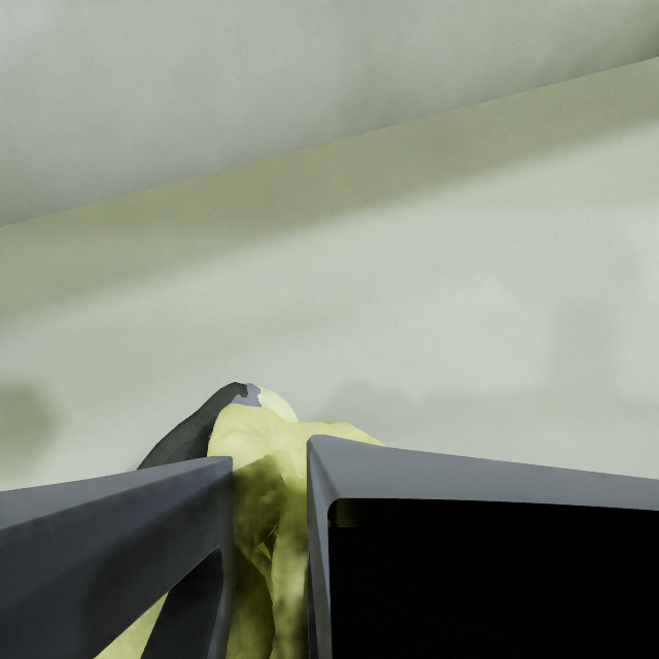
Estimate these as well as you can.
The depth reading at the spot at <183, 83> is 23.6 cm.
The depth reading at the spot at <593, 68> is 34.7 cm.
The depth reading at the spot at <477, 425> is 17.0 cm.
